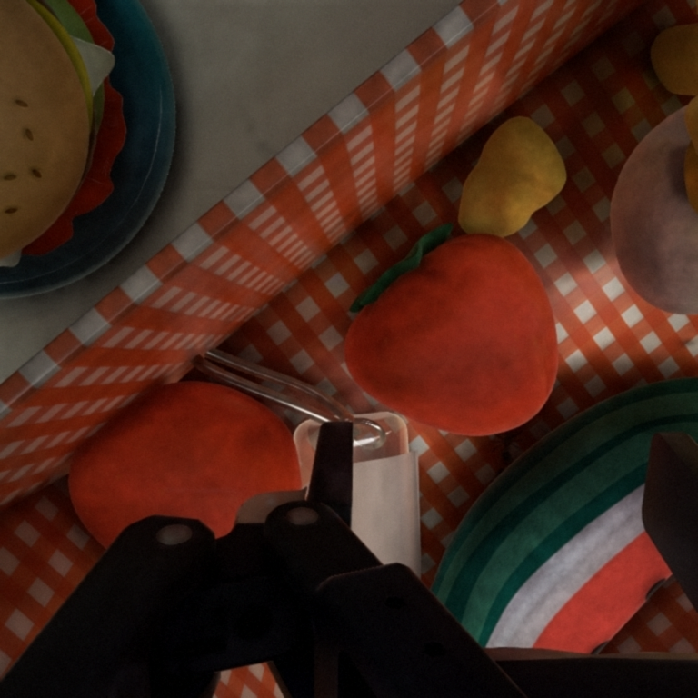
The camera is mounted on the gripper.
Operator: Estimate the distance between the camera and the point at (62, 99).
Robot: approx. 16.0 cm
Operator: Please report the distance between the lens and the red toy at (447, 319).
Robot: approx. 18.5 cm
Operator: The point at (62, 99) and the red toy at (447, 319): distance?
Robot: approx. 9.3 cm
